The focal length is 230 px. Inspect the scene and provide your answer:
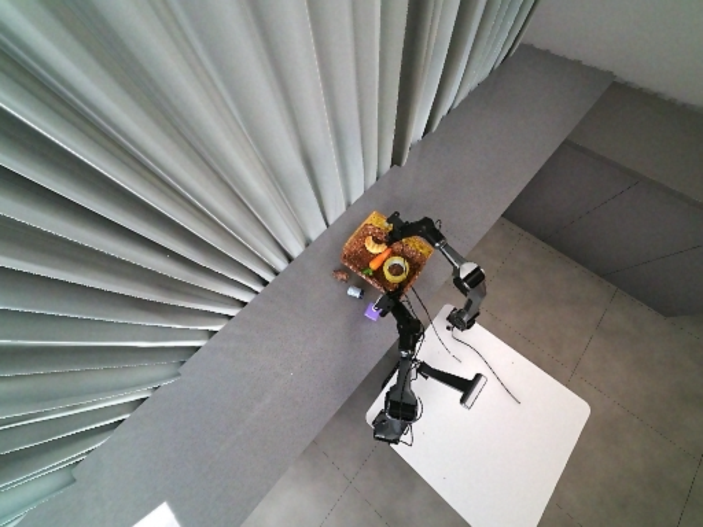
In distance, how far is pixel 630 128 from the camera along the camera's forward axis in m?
1.38

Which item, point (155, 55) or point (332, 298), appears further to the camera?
point (332, 298)

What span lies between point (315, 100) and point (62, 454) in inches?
60.08

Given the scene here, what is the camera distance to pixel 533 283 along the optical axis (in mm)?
1933

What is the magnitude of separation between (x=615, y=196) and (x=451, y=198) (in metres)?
1.11

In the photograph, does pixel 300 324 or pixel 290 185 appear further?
pixel 300 324

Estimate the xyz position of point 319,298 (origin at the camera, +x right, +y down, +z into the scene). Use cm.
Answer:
(-16.2, 17.6, 115.2)

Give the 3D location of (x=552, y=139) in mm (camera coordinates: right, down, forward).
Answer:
(1219, -753, 1389)

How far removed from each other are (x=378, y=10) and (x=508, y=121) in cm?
123.2

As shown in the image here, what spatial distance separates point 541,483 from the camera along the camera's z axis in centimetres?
91.3

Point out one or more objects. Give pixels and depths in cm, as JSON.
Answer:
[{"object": "brown wicker basket", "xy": [364, 258], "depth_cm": 109.4}]

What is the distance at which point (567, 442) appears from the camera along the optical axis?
0.95 metres

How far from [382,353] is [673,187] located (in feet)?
5.88

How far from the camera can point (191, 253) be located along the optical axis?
2.212 feet

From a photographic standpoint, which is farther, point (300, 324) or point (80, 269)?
point (300, 324)

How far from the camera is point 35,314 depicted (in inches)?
21.47

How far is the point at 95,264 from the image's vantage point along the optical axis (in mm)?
548

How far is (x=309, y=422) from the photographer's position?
3.189 feet
